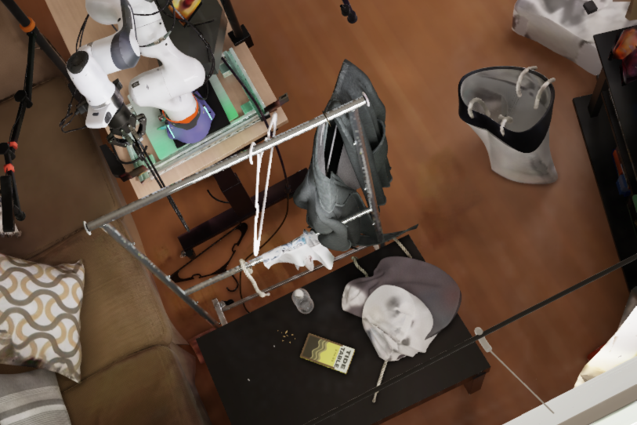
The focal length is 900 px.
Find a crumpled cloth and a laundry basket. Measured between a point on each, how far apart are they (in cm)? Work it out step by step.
Crumpled cloth: at (396, 322), depth ≈ 311.3 cm
Laundry basket: at (512, 124), depth ≈ 373.9 cm
Difference across the image ≈ 97.5 cm
Depth difference = 373.9 - 311.3 = 62.6 cm
Distance = √(difference across the image² + depth difference²) = √(97.5² + 62.6²) = 115.9 cm
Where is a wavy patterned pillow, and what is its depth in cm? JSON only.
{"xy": [12, 330], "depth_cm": 324.2}
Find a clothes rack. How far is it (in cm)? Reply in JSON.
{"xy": [200, 174], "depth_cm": 221.5}
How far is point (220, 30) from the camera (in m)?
3.24
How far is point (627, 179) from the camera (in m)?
3.39
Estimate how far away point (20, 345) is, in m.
3.25
